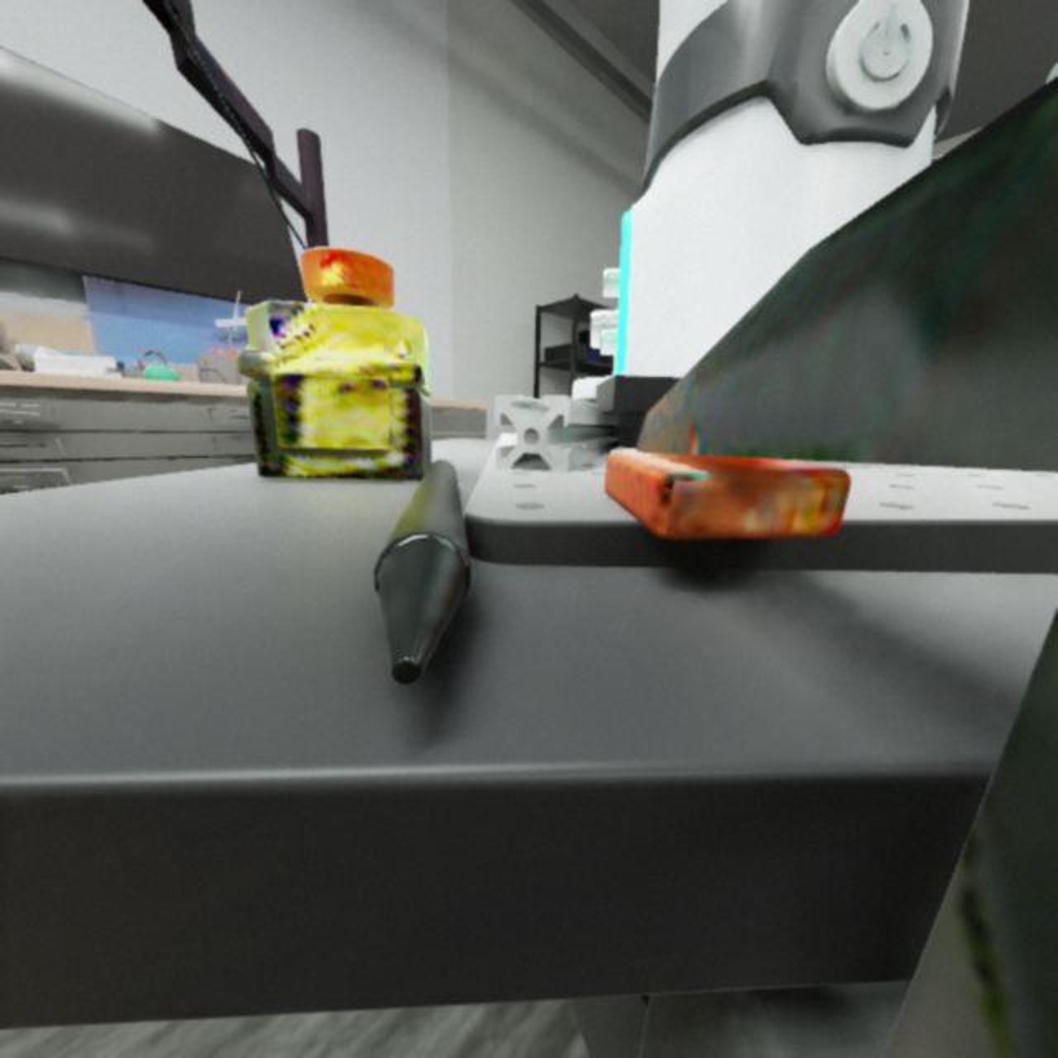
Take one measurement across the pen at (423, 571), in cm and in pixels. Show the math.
True size ≈ 1.1 cm
Edges: (382, 548), (465, 595)
Size in pixels = √((465 - 382)² + (595 - 548)²) = 95 px
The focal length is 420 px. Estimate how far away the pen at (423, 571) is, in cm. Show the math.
Depth = focal length × true size / size in pixels = 420 × 1.1 / 95 = 4.9 cm
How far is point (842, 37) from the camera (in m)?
0.140
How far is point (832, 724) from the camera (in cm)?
3.4
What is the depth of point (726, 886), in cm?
3.2
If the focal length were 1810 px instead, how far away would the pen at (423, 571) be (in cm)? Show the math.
Depth = focal length × true size / size in pixels = 1810 × 1.1 / 95 = 21.0 cm
